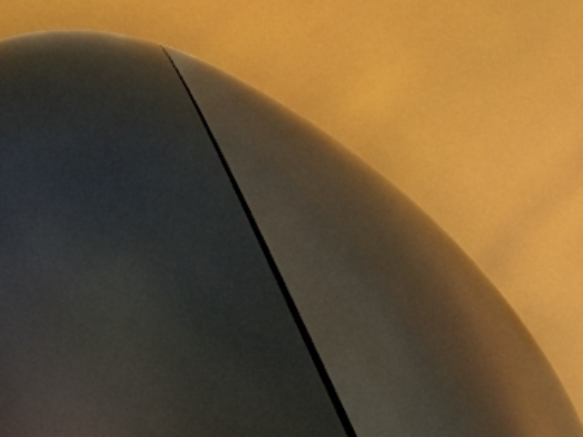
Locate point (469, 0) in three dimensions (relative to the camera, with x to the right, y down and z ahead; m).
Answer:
(0.018, -0.022, 0.171)

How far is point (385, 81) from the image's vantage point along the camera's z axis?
0.560 ft

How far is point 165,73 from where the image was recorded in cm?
11.0

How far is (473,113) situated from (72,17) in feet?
0.138

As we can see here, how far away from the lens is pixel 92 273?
9.8 centimetres

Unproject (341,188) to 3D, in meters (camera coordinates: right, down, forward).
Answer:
(0.003, -0.002, 0.107)

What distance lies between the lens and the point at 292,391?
9.6cm

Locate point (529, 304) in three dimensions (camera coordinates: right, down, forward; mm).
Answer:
(24, 9, 174)

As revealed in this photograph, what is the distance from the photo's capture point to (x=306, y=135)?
11.0 cm

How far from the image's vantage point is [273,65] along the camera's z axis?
16.9 cm

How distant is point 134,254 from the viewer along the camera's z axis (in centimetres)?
9.9

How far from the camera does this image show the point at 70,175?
0.101m

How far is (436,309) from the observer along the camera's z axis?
0.104 m
